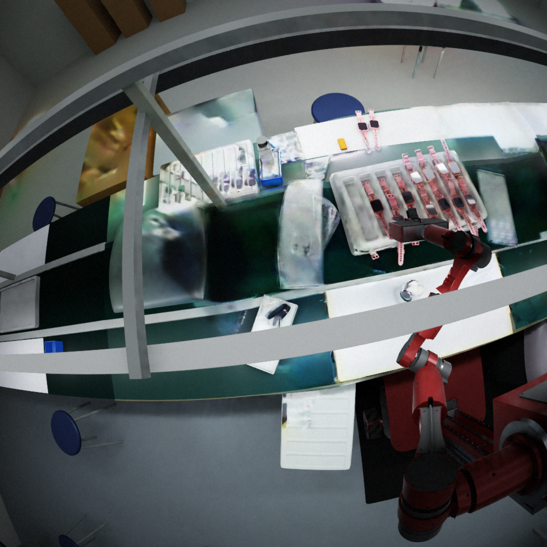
Depth to the translucent plastic bag at (305, 269), please. Round it.
91 centimeters
What's the camera depth reading for the grey strip at (238, 306)? Round it.
93 centimeters
what depth is the small bag at (317, 164) at
Round it.
100 centimeters
Can you tell me whether point (87, 219) or point (193, 301) is closer to the camera?
point (193, 301)
Distance of point (308, 49) from camera < 30 centimeters? (Y/N)
N
What's the range from the camera to point (80, 335)? Round it.
103 centimeters
Distance of point (469, 346) from the lens? Round it.
77 centimeters
